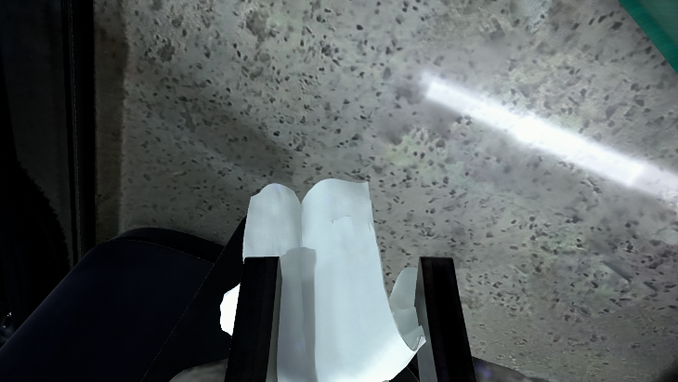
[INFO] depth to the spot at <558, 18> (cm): 23.1
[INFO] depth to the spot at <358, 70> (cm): 27.2
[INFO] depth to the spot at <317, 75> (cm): 28.1
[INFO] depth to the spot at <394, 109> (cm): 27.8
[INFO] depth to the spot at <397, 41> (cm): 25.8
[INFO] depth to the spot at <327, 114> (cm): 29.2
